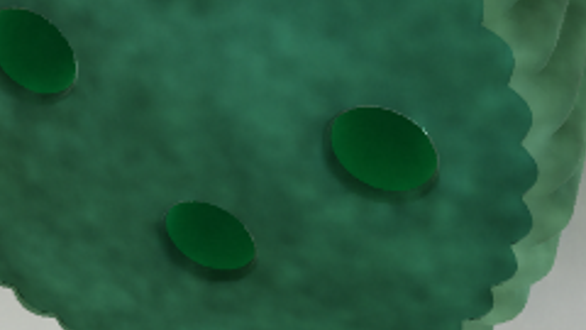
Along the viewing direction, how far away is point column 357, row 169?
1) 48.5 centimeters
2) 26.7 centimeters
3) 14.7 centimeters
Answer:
3
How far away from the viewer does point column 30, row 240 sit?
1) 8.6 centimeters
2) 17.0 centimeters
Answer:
2
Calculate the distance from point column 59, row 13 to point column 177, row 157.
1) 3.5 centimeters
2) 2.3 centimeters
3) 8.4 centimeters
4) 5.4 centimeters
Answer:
2
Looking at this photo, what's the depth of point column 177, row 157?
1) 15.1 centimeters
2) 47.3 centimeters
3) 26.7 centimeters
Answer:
1
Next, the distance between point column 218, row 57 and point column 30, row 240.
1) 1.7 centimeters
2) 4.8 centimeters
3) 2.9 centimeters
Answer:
2
